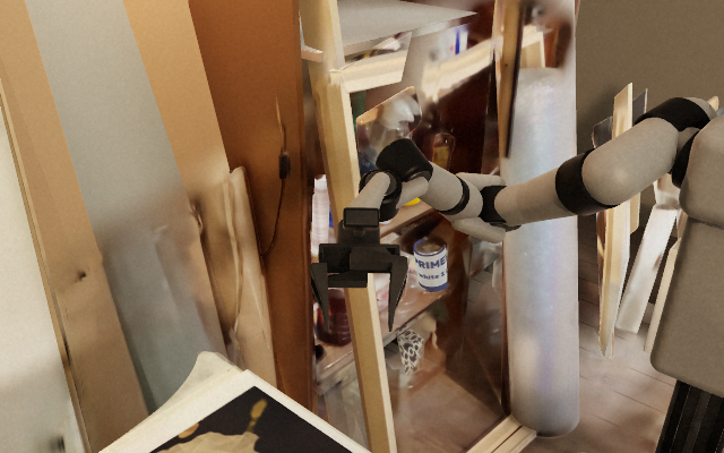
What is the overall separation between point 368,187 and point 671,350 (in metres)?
0.550

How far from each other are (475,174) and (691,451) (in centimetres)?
63.6

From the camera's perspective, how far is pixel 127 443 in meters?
0.642

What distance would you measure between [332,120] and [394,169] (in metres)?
0.397

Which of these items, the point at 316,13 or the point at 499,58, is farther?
the point at 499,58

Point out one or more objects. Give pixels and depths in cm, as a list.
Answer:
- white roll (552, 257): 174.1 cm

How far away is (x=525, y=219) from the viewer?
111.3 cm

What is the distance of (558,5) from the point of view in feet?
5.182

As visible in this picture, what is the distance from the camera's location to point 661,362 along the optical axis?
1.080m

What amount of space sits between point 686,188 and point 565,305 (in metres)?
0.886

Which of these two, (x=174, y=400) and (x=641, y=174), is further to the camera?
(x=641, y=174)

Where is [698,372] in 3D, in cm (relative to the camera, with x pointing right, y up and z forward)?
(51.0, -22.0, 104.7)

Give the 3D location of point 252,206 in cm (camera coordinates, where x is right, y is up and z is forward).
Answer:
(-23.6, 4.3, 149.4)

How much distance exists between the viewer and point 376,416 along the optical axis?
1479 mm

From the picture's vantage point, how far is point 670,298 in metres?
1.039

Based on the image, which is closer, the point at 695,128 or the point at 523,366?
the point at 695,128

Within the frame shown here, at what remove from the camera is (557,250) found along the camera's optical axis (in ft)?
5.703

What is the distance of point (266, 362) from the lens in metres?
1.577
